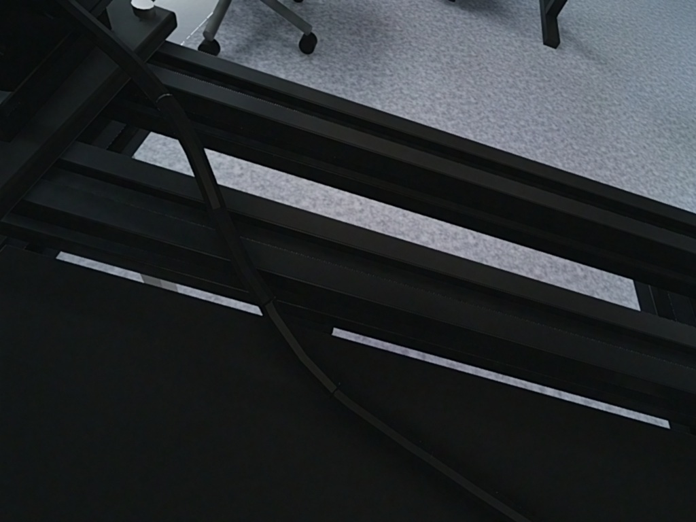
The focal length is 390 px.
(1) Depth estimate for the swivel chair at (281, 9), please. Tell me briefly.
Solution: 138.9 cm from the camera.
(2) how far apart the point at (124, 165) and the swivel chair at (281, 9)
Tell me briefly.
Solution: Approximately 153.0 cm.
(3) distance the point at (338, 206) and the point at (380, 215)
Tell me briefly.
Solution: Approximately 12.6 cm.
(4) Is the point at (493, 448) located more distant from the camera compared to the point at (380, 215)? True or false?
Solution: False
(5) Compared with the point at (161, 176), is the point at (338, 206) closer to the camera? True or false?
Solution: False
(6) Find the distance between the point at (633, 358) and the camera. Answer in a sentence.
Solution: The point at (633, 358) sits about 14.3 cm away.
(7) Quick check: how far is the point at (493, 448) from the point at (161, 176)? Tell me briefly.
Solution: Around 15.3 cm, point to point.
